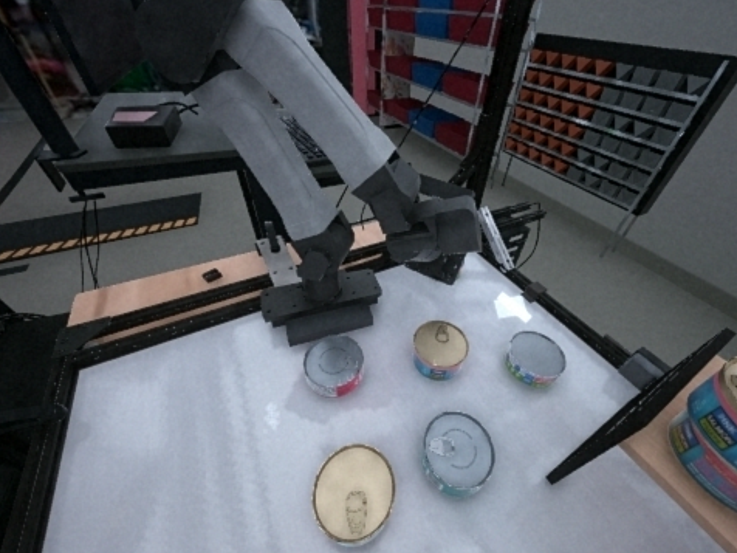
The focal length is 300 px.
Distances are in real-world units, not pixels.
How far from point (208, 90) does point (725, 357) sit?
2.387m

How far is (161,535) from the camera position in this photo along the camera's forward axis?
13.32 inches

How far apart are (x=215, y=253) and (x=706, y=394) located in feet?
7.179

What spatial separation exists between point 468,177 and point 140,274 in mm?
1968

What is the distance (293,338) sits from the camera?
489mm

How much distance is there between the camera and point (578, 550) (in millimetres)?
299

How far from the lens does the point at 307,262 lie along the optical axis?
17.46 inches

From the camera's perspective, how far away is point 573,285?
5.813 feet

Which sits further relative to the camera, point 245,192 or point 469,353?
point 245,192

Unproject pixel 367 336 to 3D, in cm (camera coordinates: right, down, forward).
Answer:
(0.6, 10.1, 51.3)

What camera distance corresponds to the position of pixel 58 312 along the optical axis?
167.7cm

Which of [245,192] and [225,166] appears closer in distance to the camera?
[225,166]

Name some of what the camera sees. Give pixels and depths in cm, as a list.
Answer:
- can [731, 426]: 18.1 cm

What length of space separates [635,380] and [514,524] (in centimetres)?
28.7

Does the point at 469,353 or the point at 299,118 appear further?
the point at 469,353

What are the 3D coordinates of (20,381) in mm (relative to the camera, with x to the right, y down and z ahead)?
(-754, 231, 771)

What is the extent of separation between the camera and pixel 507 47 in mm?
442

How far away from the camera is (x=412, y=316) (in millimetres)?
543
